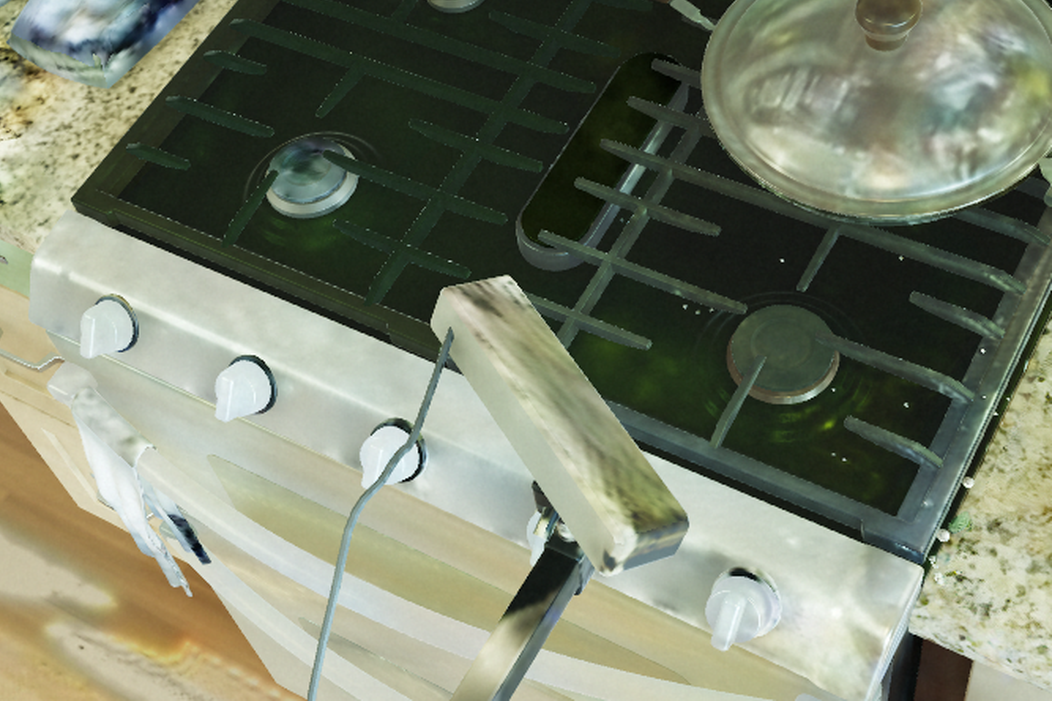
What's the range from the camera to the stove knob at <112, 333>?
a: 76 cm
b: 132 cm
b
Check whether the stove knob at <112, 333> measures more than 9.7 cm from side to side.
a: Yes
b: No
b
